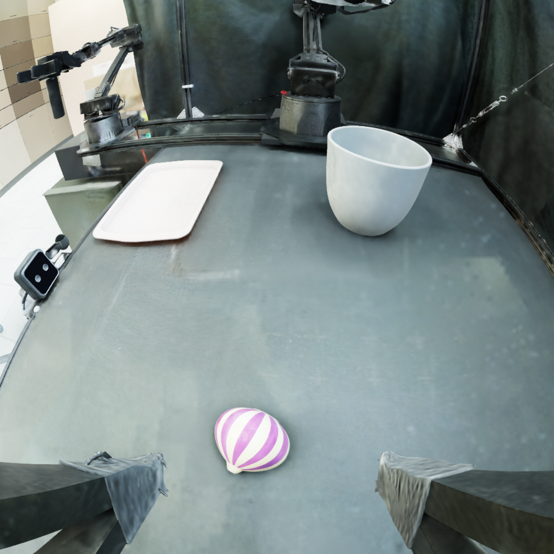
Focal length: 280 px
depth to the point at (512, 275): 30 centimeters
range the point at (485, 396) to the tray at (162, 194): 49 centimeters
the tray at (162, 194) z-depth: 40 centimeters
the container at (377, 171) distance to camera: 25 centimeters
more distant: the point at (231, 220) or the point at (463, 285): The point at (231, 220)
